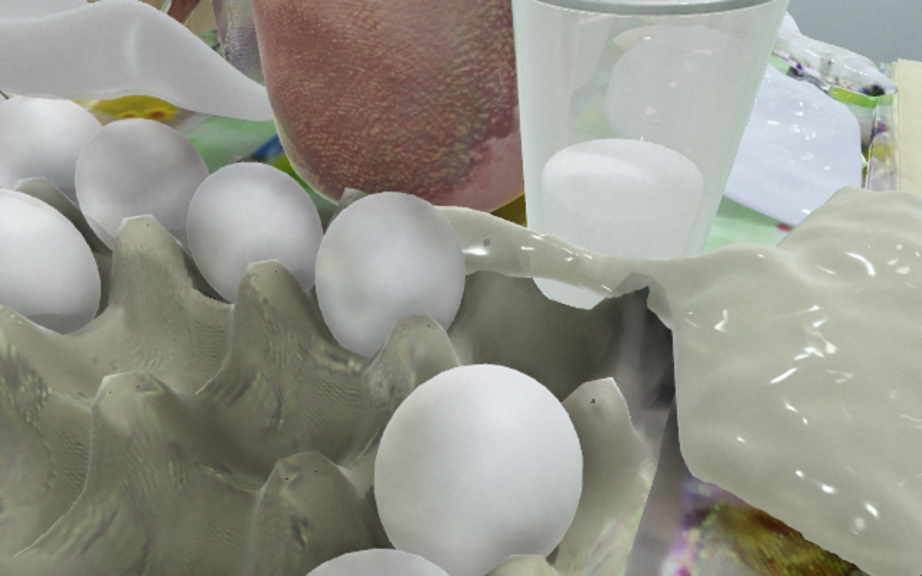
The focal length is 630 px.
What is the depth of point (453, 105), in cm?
21.9
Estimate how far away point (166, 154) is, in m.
0.209
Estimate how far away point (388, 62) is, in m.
0.208
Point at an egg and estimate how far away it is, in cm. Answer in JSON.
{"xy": [516, 491], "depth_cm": 11.3}
